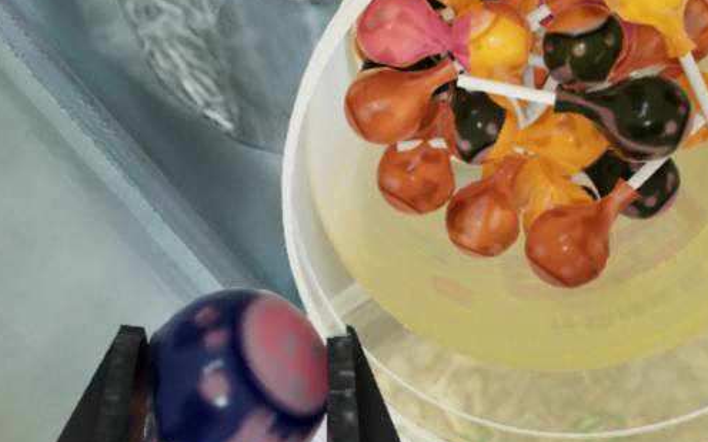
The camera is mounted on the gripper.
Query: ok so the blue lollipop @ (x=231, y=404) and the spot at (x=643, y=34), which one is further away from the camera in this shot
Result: The spot at (x=643, y=34)
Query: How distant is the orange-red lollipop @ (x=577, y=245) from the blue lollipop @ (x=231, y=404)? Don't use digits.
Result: One hundred eighty-seven millimetres
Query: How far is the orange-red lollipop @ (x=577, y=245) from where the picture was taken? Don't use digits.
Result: Two hundred eighty-five millimetres
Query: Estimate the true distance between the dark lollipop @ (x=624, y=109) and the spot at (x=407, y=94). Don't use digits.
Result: Sixty-seven millimetres
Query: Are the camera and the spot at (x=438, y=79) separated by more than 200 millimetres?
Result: Yep
